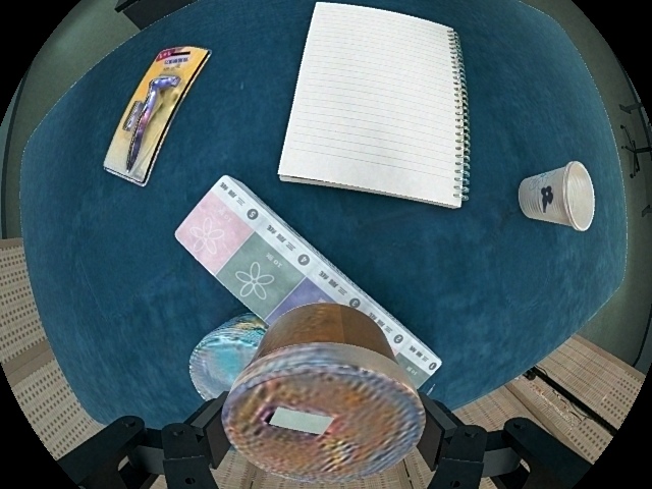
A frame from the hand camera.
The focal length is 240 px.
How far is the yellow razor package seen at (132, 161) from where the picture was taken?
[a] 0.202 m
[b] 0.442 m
a
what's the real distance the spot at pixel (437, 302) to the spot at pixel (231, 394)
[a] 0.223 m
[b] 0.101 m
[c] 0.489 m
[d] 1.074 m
a
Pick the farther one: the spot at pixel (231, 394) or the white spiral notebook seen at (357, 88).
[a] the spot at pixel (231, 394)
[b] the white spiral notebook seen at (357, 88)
b
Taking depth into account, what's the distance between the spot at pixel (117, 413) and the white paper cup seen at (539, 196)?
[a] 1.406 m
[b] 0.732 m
b
